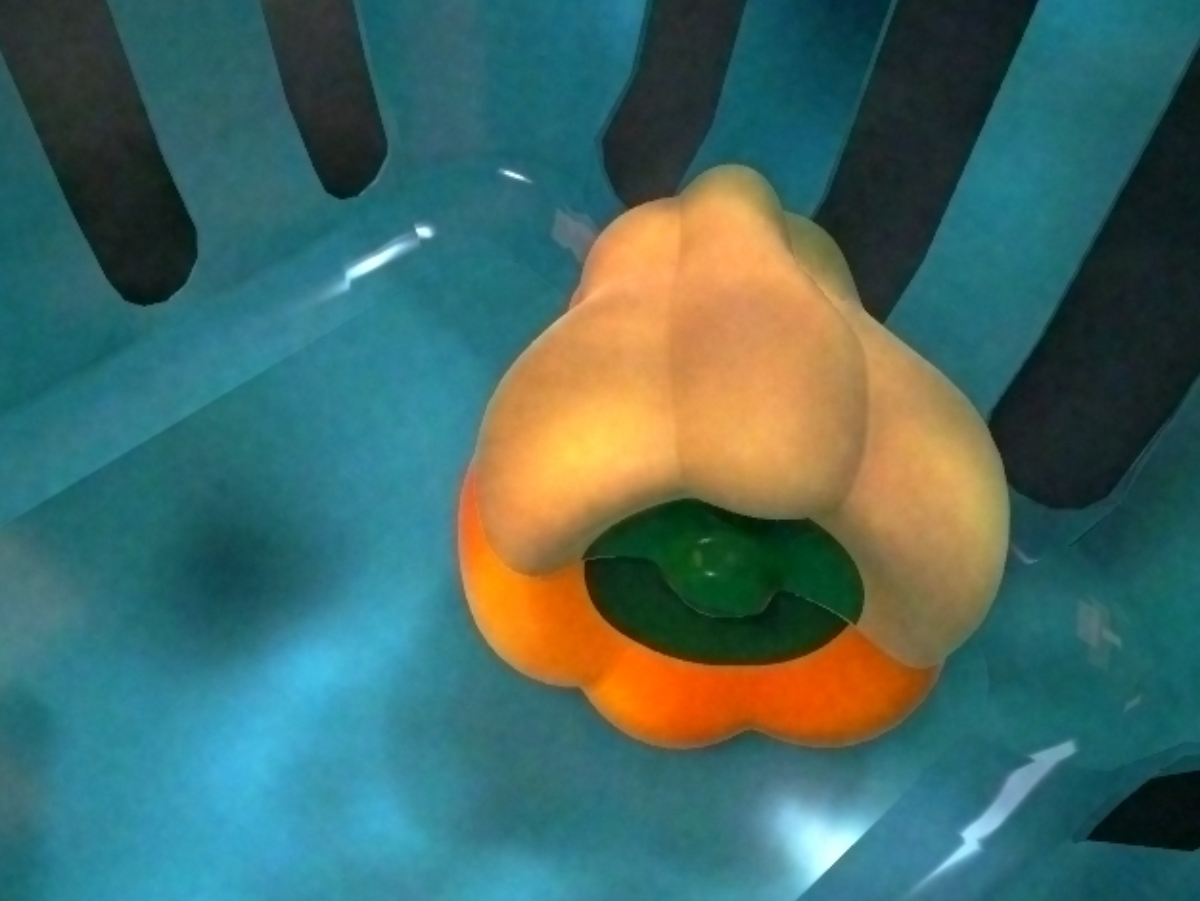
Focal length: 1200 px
Planning a pinch grasp on the orange pepper: how wide is it?
Answer: Around 44 millimetres
